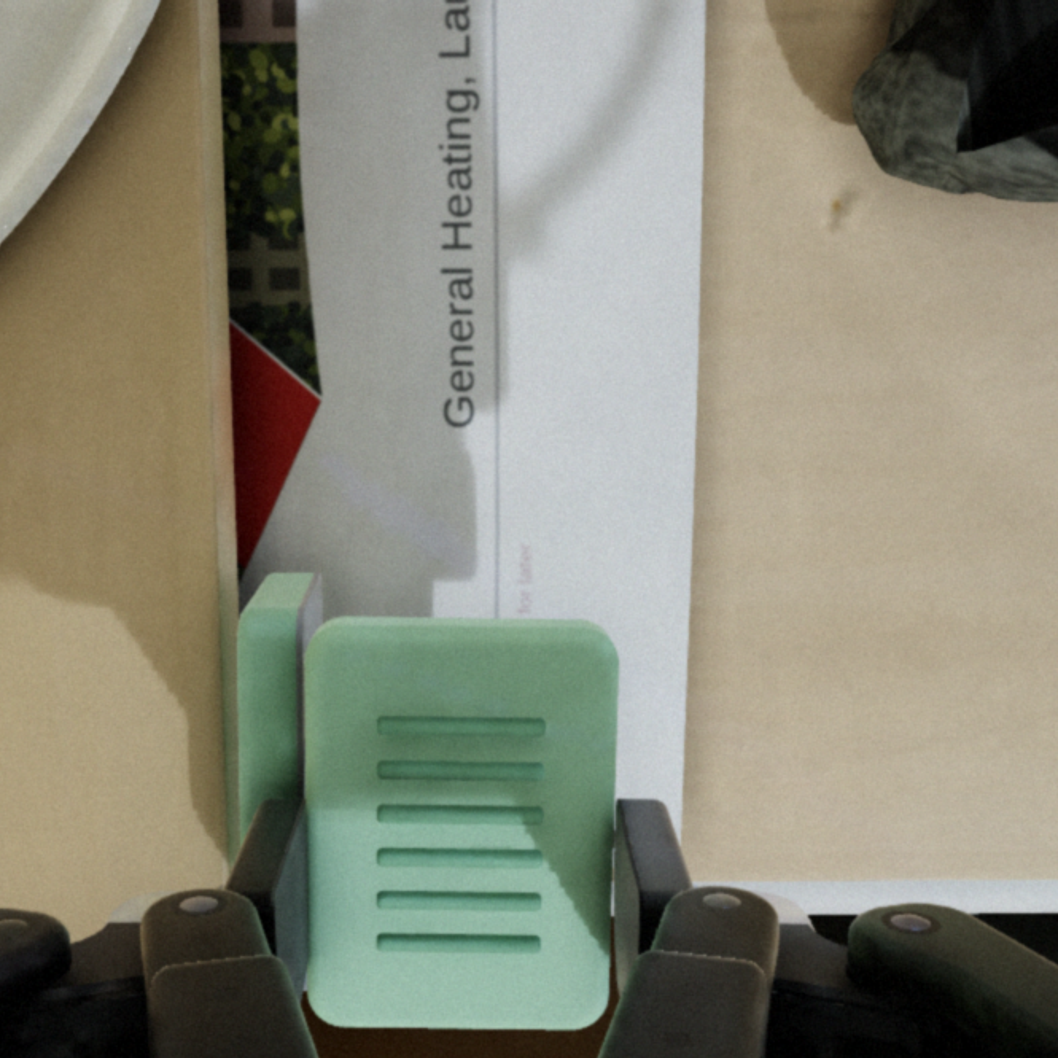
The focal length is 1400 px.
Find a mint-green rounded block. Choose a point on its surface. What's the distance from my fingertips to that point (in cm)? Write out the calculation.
Where the fingertips would meet: at (459, 865), depth ~ 19.6 cm
Mint-green rounded block: at (427, 723), depth ~ 18.2 cm
Forward = object depth - fingertip depth = 18.2 - 19.6 = -1.4 cm
Right of the fingertips ~ -0.4 cm
Down from the fingertips ~ -2.1 cm
Distance = sqrt(forward**2 + right**2 + down**2) = sqrt((-1.4)**2 + (-0.4)**2 + (-2.1)**2) = 2.6 cm
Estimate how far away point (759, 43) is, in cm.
23.6
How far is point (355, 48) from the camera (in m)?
0.231
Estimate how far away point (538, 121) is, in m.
0.233
